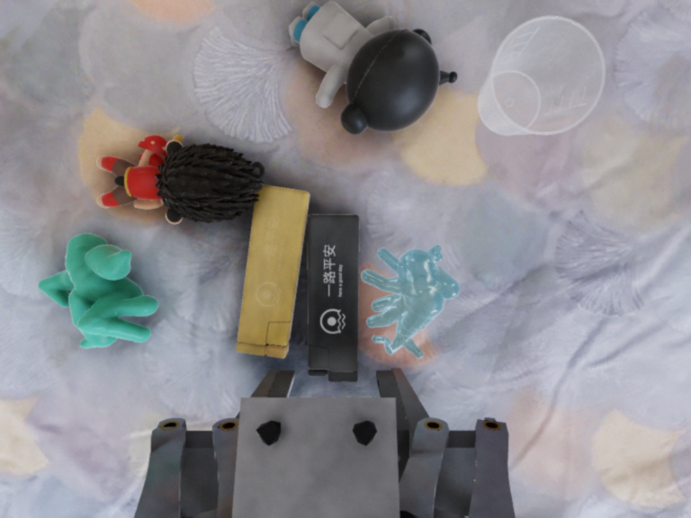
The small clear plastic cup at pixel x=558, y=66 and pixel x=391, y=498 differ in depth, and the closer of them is pixel x=391, y=498.
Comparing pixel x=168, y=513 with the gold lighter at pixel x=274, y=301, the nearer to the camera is pixel x=168, y=513.
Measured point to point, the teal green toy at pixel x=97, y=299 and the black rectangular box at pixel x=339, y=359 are 113 millimetres apart.
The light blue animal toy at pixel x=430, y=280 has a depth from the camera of 175 millimetres.
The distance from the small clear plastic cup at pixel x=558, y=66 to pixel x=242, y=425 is 184 millimetres.
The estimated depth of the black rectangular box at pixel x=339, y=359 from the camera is 192 millimetres.
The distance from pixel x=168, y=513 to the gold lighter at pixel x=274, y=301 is 102 millimetres.
